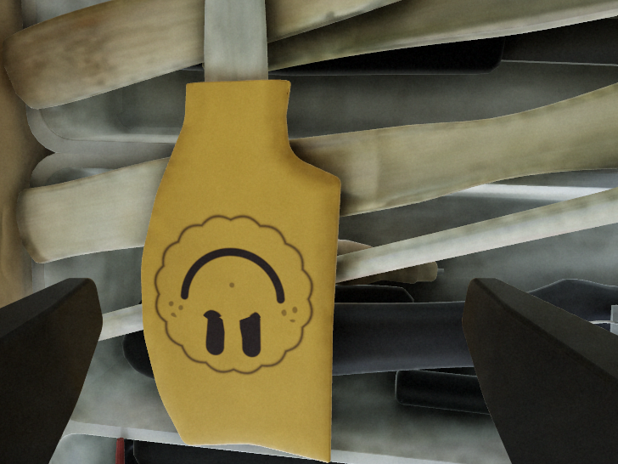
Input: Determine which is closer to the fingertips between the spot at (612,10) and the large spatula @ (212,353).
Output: the large spatula @ (212,353)
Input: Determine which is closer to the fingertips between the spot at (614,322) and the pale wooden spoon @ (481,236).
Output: the pale wooden spoon @ (481,236)
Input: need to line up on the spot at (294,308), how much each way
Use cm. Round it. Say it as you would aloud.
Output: right: zero centimetres / down: three centimetres
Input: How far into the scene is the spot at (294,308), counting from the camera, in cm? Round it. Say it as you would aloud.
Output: fourteen centimetres
